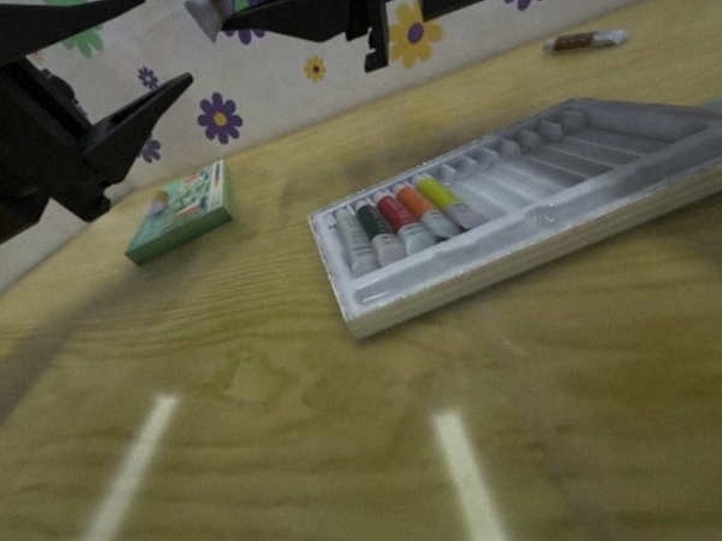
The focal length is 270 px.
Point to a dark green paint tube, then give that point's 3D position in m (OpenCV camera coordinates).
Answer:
[389, 255], at (0.009, -0.007, 0.128)

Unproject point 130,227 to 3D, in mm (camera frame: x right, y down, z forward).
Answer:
(-310, -56, 309)

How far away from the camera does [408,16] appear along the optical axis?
13.82 inches

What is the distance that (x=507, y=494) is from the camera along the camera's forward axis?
0.072m

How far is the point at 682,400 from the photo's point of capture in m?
0.081

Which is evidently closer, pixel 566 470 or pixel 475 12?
pixel 566 470

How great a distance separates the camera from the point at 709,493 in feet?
0.224

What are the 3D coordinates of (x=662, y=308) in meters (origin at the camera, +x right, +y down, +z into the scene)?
(0.090, 0.012, 0.099)

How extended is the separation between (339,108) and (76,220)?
453mm

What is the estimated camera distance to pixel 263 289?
152 mm

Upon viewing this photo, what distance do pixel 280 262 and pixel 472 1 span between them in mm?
168

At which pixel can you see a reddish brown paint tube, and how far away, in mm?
(214,13), 139 mm

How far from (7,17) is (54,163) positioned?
0.187 ft

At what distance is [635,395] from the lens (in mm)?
83

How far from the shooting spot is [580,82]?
0.241 m

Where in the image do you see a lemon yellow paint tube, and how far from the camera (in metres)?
[463, 217], 0.133 metres

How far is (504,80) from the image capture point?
29.9 cm

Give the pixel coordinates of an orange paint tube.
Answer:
(434, 219)

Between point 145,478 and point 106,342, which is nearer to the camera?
point 145,478

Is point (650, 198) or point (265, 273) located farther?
point (265, 273)

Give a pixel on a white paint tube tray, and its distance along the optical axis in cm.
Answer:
(626, 155), 15.2 cm

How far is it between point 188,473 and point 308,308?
7.8 centimetres

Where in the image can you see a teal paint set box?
(205, 191)
